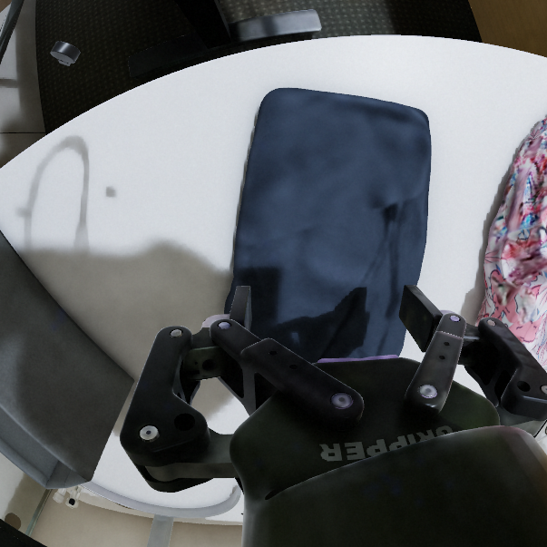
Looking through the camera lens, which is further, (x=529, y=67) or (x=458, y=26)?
(x=458, y=26)

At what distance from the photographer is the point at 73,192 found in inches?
8.07

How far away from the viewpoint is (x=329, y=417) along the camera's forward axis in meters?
0.065

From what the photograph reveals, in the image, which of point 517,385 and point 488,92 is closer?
point 517,385

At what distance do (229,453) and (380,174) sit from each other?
17.3 cm

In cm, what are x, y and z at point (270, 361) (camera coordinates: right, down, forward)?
(-0.1, 2.6, 8.4)

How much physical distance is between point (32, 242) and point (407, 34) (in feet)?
4.045

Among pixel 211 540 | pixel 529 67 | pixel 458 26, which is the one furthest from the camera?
pixel 458 26

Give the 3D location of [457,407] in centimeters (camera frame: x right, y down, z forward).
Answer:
(5.5, 4.0, 6.8)

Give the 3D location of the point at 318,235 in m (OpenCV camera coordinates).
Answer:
(0.030, -0.025, 0.188)

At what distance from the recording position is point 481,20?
462mm

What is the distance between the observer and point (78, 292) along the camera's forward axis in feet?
0.793

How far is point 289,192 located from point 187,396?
0.135 m

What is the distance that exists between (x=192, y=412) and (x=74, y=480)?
244mm

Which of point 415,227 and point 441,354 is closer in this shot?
point 441,354

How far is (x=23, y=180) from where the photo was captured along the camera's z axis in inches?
7.80

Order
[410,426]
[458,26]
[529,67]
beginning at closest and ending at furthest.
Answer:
[410,426], [529,67], [458,26]

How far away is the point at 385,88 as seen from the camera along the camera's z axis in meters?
0.174

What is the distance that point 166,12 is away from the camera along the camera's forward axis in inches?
27.67

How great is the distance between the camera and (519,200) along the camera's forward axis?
6.96 inches

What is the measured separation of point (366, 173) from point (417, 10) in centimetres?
116.7

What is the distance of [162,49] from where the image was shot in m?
0.693

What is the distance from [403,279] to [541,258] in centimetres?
13.0
